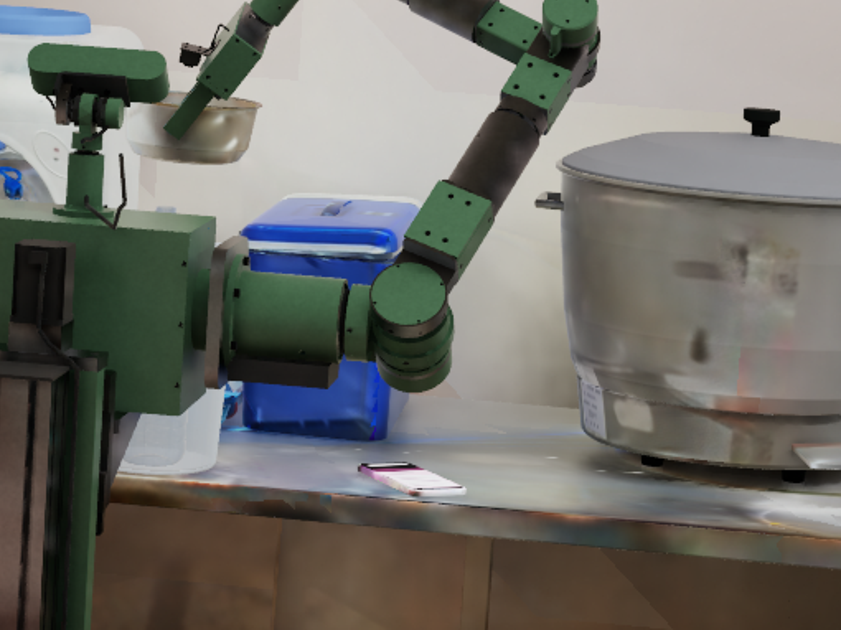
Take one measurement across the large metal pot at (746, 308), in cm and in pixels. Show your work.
Physical span ~ 35.6 cm
Endpoints: (733, 466), (756, 196)
Span in the image = sqrt((756 - 733)**2 + (466 - 196)**2) = 271 px
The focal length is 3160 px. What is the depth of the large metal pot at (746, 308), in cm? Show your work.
Depth = focal length * physical span / span in the image = 3160 * 35.6 / 271 = 415.1 cm
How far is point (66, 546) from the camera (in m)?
3.296
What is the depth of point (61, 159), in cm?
416.0
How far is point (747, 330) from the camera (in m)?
3.951
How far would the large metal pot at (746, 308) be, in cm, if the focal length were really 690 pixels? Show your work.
Depth = focal length * physical span / span in the image = 690 * 35.6 / 271 = 90.6 cm
